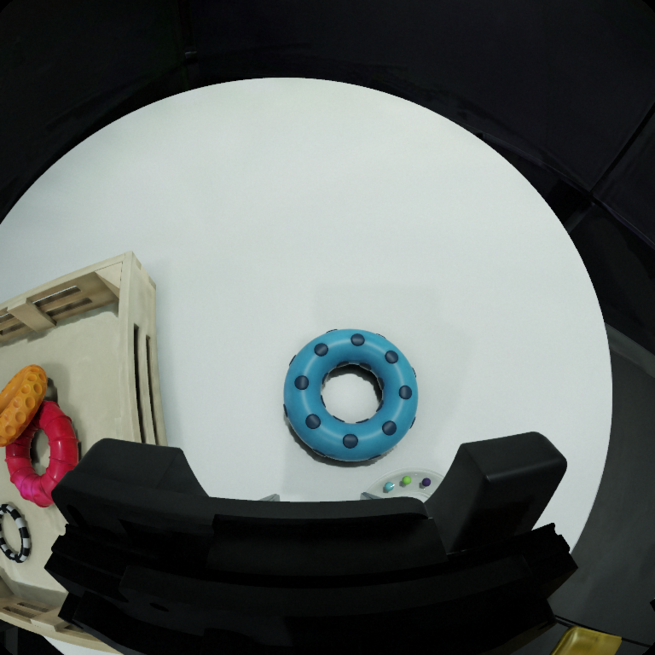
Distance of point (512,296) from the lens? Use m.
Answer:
0.282m
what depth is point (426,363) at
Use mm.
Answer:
247mm
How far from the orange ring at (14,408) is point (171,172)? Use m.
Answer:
0.324m
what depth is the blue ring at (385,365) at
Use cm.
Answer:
21.8cm
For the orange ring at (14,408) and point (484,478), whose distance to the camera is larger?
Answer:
the orange ring at (14,408)
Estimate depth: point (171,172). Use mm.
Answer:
335mm
